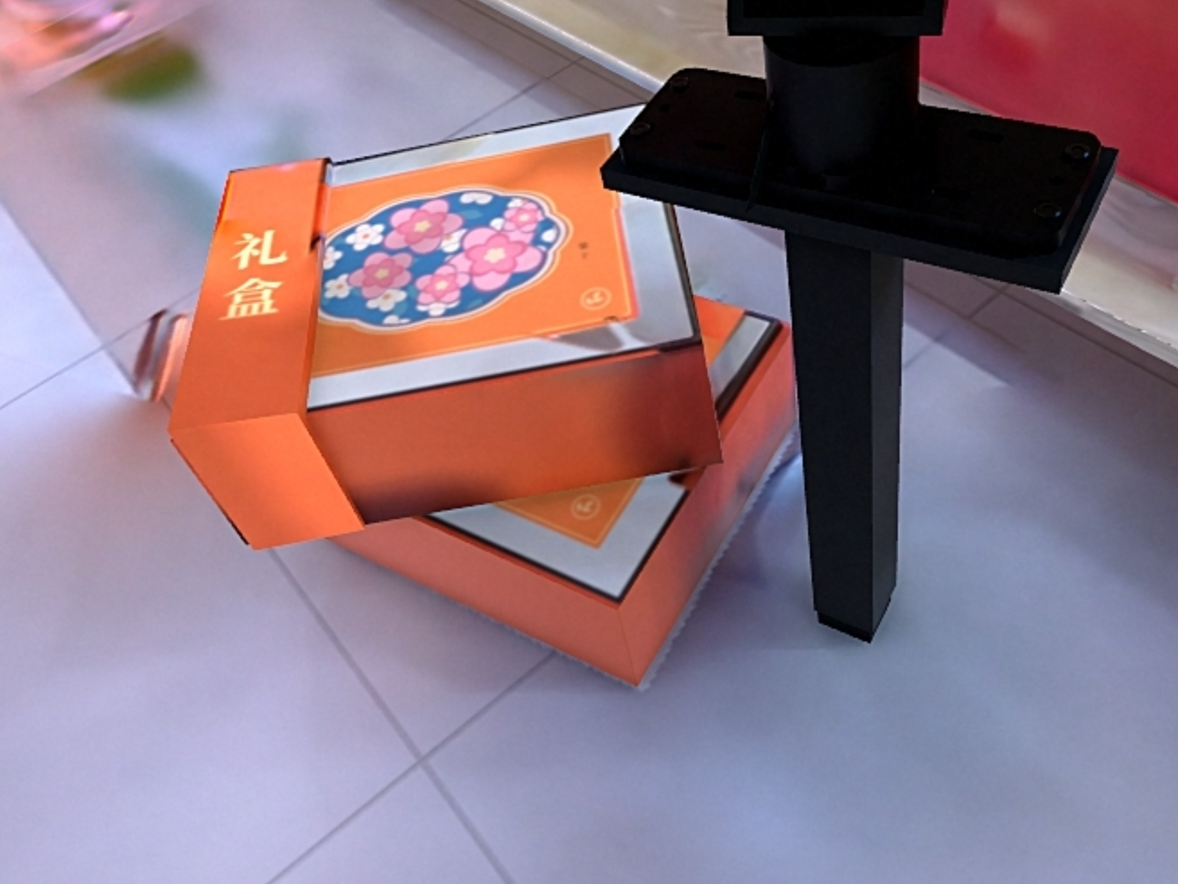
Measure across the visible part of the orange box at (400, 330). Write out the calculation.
True span ≈ 32.9 cm
Edge pixels: (181, 372), (689, 276)
Apparent span = sqrt((689 - 181)^2 + (372 - 276)^2) = 517 px
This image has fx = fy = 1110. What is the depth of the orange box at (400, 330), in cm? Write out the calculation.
Distance from the camera = focal length * true span / apparent span = 1110 * 32.9 / 517 = 70.6 cm
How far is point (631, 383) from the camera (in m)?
0.681
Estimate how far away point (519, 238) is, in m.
0.764
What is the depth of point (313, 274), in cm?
76.2
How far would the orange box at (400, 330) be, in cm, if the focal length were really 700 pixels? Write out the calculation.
Distance from the camera = focal length * true span / apparent span = 700 * 32.9 / 517 = 44.5 cm
